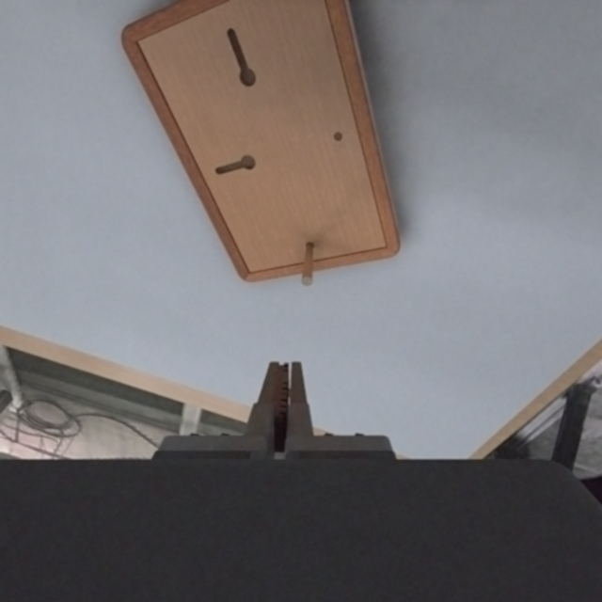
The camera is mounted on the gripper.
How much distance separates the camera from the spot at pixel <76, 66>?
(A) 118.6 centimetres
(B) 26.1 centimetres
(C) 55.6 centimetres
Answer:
(B) 26.1 centimetres
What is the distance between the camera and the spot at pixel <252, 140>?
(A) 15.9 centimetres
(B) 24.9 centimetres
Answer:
(B) 24.9 centimetres
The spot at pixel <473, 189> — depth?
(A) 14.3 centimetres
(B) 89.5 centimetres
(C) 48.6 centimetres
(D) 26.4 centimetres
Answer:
(D) 26.4 centimetres
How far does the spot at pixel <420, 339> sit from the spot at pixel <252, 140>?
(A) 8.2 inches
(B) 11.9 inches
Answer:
(A) 8.2 inches
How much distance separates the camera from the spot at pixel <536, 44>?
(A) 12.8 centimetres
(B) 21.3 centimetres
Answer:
(B) 21.3 centimetres
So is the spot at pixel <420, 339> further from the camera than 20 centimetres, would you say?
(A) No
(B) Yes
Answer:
(B) Yes
